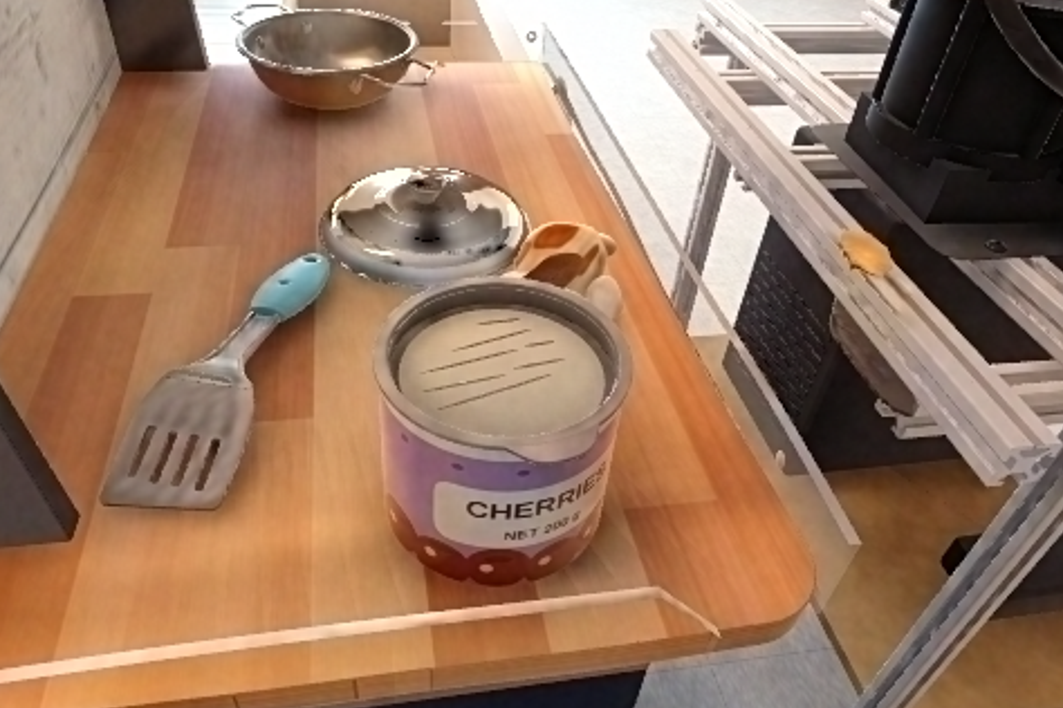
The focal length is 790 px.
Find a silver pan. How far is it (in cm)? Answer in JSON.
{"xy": [328, 66], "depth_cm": 46.1}
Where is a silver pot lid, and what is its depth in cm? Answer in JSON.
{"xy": [413, 220], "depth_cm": 31.8}
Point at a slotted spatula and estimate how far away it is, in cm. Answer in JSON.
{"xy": [218, 379], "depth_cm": 23.5}
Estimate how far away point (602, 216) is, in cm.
35.4
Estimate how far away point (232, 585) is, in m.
0.203
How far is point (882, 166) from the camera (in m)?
0.392
